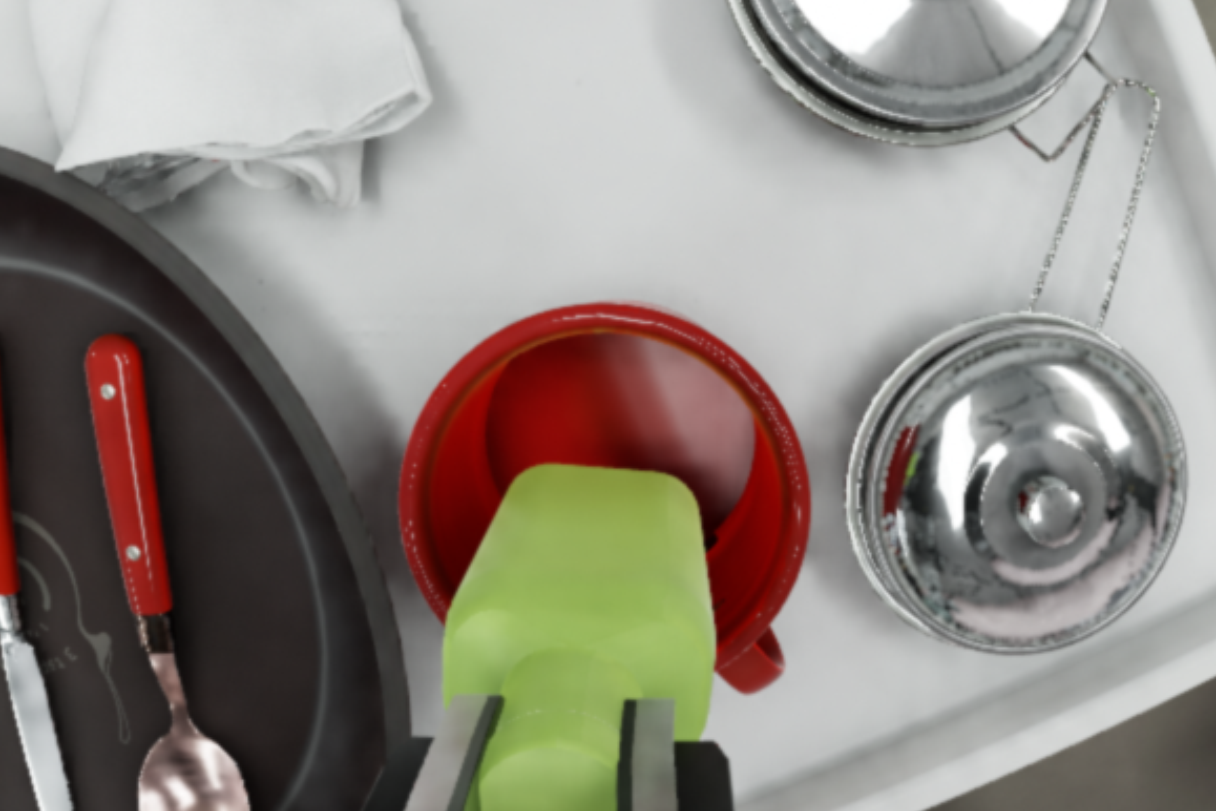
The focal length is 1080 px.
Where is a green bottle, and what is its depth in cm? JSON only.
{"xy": [620, 555], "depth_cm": 17.7}
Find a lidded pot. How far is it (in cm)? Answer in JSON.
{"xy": [849, 120], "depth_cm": 25.6}
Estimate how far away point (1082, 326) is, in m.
0.279
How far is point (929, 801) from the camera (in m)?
0.311
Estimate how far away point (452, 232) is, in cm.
29.8
